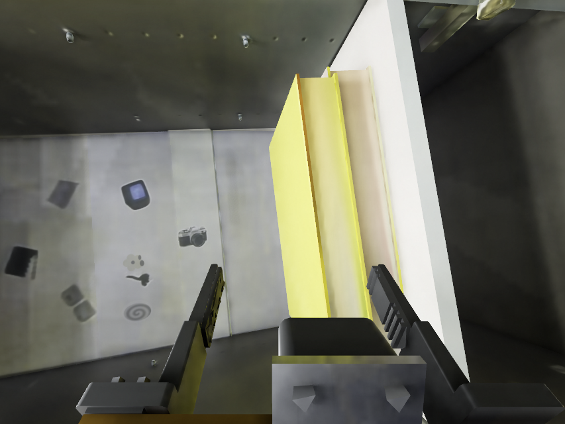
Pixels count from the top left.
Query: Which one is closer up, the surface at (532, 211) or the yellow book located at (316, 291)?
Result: yellow book located at (316, 291)
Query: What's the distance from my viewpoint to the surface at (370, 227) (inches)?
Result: 8.6
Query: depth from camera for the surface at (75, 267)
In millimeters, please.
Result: 382
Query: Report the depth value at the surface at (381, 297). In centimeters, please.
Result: 12.3
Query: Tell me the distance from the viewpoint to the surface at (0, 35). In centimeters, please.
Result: 20.7
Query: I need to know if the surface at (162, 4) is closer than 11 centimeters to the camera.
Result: No
